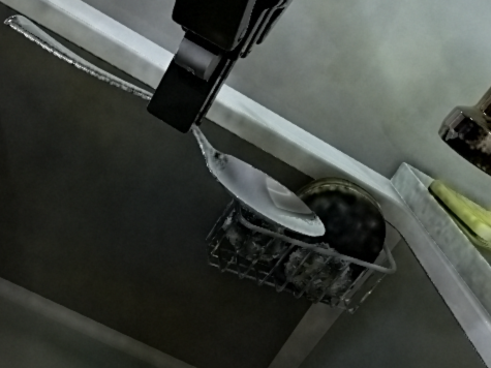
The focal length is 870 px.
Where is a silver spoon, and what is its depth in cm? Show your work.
Position in the image: (236, 174)
Edges: (202, 153), (320, 235)
Size in pixels = √((320 - 202)² + (235 - 153)²) = 144 px
Actual size ≈ 6.0 cm
Depth = focal length · actual size / size in pixels = 870 · 6.0 / 144 = 36.2 cm
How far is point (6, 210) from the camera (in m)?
0.703
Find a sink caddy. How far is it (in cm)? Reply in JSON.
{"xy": [238, 210], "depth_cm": 68.8}
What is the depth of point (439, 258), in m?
0.672
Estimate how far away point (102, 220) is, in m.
0.718
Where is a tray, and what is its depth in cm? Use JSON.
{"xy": [488, 286], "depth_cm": 61.1}
